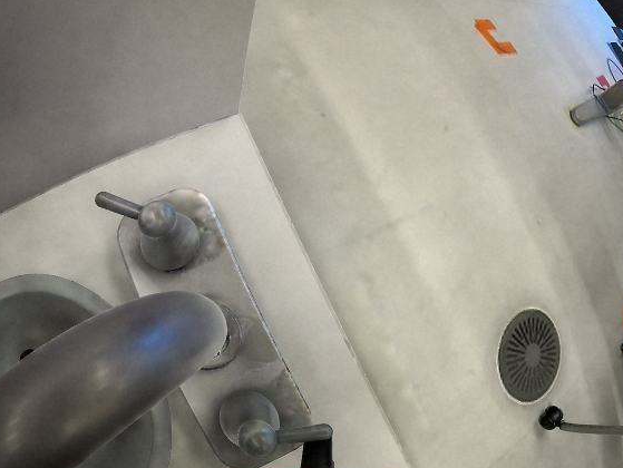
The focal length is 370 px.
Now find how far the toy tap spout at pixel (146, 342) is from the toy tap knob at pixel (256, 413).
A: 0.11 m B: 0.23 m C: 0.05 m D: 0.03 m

A: 0.11 m

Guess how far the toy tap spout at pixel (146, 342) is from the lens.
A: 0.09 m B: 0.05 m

B: 0.05 m

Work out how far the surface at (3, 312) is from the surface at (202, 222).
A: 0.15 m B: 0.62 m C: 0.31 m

A: 0.15 m

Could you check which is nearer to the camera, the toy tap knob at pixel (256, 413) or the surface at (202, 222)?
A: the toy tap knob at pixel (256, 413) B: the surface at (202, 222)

A: the toy tap knob at pixel (256, 413)

